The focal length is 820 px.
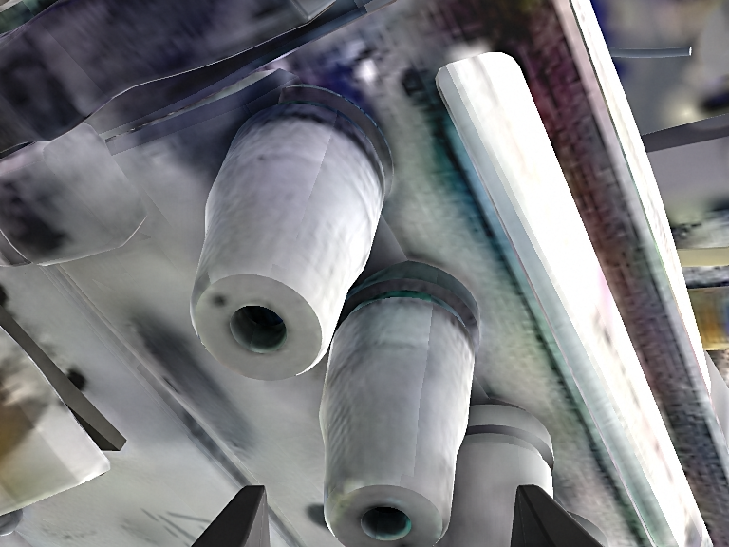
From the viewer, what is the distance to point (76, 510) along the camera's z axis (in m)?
0.23

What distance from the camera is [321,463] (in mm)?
173

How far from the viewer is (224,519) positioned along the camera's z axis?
98 mm

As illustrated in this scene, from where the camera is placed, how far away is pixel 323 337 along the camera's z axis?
9.4 centimetres

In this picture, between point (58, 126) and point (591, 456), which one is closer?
point (58, 126)

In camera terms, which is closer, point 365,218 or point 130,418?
point 365,218

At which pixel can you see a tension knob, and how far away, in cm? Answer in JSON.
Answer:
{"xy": [372, 382], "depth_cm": 11.8}

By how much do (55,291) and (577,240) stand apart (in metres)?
0.10

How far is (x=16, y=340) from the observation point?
6.74 inches

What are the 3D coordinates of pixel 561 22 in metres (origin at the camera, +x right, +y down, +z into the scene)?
(0.025, -0.032, 0.103)

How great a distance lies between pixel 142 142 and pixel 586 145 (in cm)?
6.7

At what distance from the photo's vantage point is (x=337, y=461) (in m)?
0.11

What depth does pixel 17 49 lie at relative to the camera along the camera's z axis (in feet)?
0.36

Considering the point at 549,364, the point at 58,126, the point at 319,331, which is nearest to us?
the point at 319,331

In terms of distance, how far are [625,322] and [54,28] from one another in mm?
96

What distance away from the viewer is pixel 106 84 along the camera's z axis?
112 mm

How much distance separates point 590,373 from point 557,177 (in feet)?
0.12

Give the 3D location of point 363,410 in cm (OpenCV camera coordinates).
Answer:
(0.0, 1.9, 11.5)
